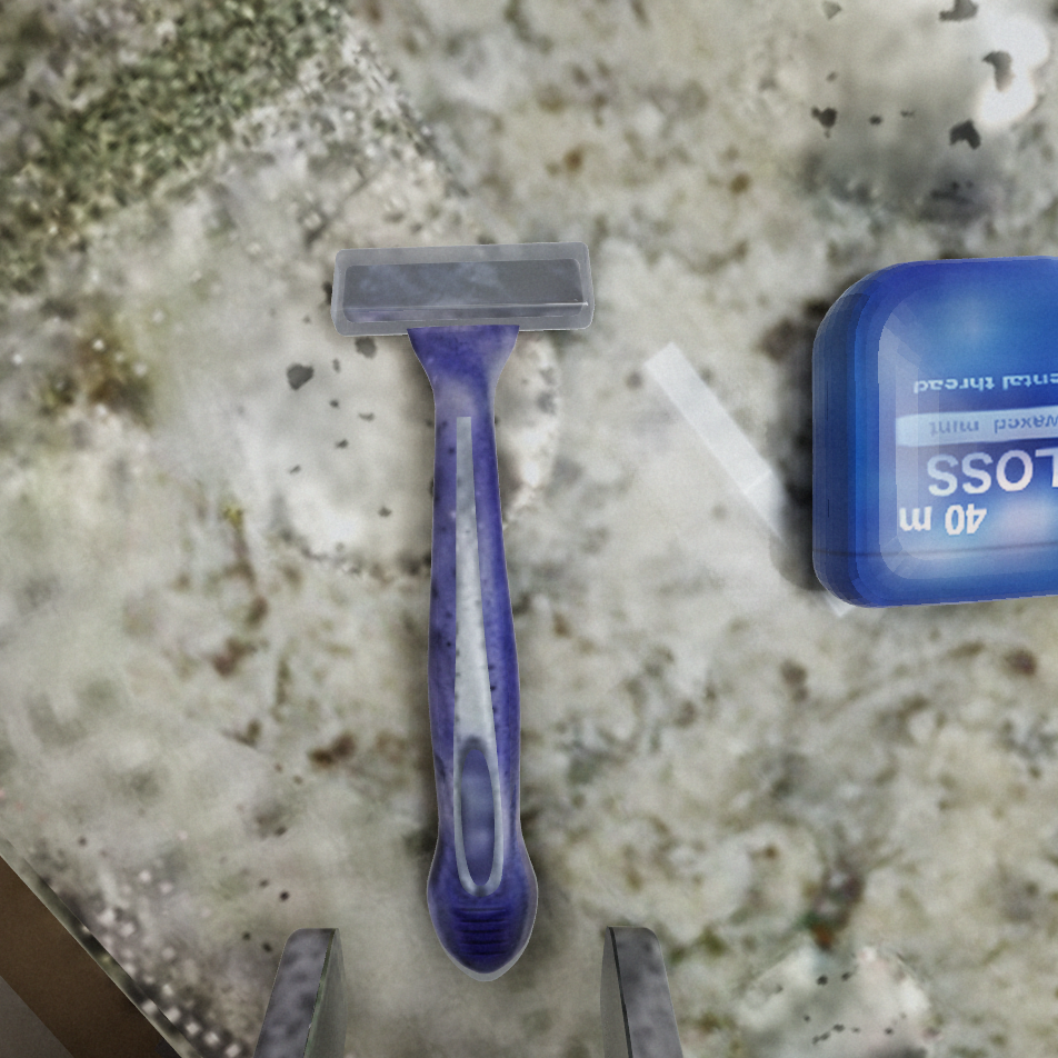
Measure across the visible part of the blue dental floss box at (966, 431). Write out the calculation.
Physical size ~ 5.1 cm
Endpoints: (966, 259), (966, 603)
Size in pixels = 603 - 259 = 344 px
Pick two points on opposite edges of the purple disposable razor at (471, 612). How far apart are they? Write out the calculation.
Physical size ~ 12.4 cm
Endpoints: (460, 245), (483, 981)
Size in pixels = sqrt((483 - 460)**2 + (981 - 245)**2) = 736 px
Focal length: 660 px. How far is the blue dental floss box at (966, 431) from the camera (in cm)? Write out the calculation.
Depth = focal length * physical size / size in pixels = 660 * 5.1 / 344 = 9.8 cm
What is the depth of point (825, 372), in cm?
10.5
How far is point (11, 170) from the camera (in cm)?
11.2
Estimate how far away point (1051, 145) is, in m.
0.112
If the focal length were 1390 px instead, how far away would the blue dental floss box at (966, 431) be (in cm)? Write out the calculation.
Depth = focal length * physical size / size in pixels = 1390 * 5.1 / 344 = 20.6 cm
